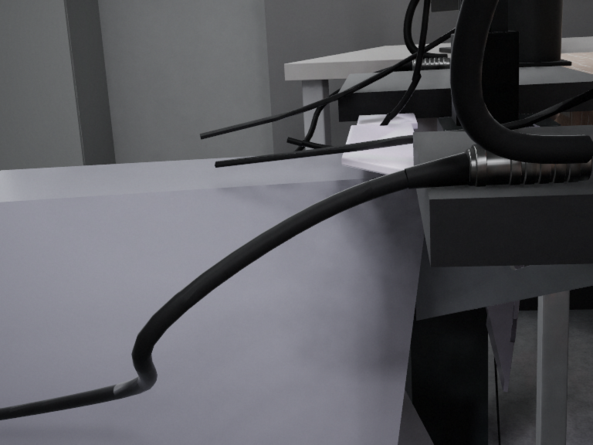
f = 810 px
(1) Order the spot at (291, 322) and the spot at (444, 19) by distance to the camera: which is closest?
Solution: Going with the spot at (291, 322).
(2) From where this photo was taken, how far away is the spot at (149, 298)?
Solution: The depth is 51.6 cm.
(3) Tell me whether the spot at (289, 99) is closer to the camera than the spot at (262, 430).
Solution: No
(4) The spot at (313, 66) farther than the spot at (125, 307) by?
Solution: by 90.9 cm
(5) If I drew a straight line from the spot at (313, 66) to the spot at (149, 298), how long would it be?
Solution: It comes to 97.3 cm.
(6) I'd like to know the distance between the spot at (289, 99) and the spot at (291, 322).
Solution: It comes to 175.4 cm.
